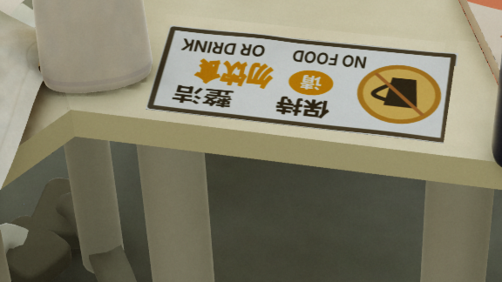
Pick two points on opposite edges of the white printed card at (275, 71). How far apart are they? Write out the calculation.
Real size ~ 22.1 cm
Endpoints: (160, 58), (479, 95)
Size in the image = sqrt((479 - 160)**2 + (95 - 58)**2) = 321 px
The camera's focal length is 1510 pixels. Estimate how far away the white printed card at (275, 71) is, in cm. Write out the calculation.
Distance from the camera = focal length * real size / size in the image = 1510 * 22.1 / 321 = 104.0 cm
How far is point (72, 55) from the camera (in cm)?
99.0
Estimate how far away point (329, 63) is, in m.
1.04
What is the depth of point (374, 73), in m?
1.03
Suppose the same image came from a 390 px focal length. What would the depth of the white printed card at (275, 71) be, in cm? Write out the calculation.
Distance from the camera = focal length * real size / size in the image = 390 * 22.1 / 321 = 26.9 cm
